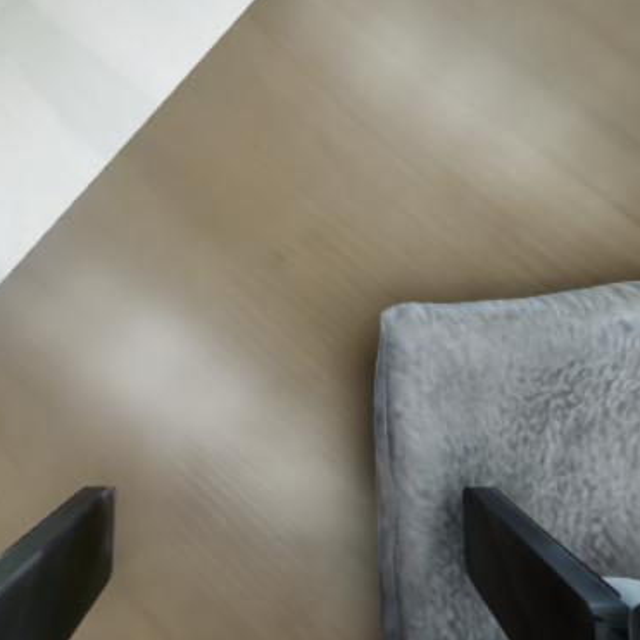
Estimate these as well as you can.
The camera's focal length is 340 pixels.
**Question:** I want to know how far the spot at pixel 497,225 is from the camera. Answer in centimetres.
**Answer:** 11.8 centimetres

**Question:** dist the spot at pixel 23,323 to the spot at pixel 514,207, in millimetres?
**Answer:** 171 millimetres

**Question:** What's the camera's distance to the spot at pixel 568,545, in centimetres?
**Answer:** 10.6 centimetres

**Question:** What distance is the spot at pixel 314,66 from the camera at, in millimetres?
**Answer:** 115 millimetres

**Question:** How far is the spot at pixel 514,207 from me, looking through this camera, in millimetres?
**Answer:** 119 millimetres

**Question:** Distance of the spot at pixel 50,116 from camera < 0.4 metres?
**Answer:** no

